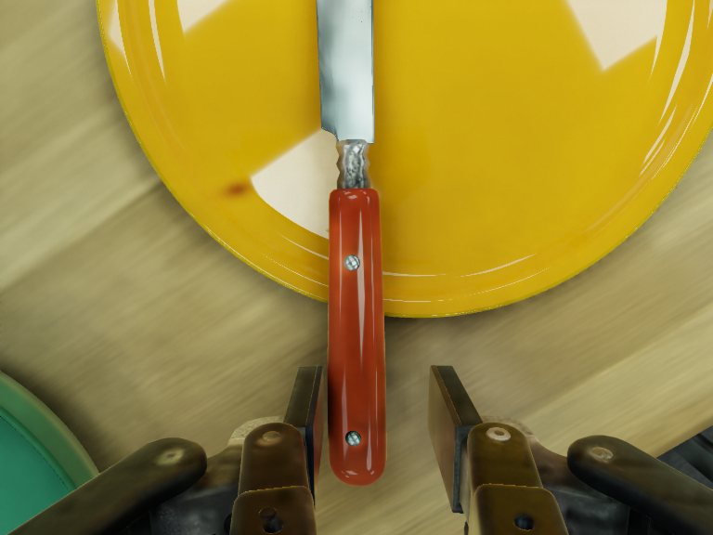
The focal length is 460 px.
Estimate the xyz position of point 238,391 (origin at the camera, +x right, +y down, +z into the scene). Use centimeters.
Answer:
(-4.0, 4.2, 15.4)

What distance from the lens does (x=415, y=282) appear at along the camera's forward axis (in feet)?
0.471

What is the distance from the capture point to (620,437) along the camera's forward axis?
0.162 m

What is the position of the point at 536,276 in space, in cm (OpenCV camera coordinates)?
(5.5, 0.3, 14.0)

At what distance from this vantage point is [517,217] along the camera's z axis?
0.472 feet

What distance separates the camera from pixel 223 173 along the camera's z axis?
138 mm

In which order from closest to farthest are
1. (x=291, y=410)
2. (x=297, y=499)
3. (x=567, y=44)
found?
(x=297, y=499), (x=291, y=410), (x=567, y=44)

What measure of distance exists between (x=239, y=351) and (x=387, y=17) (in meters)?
0.113

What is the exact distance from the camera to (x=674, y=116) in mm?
136

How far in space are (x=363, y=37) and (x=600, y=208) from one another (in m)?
0.088

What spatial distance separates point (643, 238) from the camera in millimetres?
149

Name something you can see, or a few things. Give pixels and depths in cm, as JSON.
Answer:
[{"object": "knife", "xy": [356, 57], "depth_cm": 12.4}]

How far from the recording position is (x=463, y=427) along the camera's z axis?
0.101 meters

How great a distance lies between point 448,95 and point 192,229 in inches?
3.51

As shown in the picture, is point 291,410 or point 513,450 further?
point 291,410

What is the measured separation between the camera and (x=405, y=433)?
0.159 meters

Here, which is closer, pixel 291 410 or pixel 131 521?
pixel 131 521

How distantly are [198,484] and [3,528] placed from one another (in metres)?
0.126
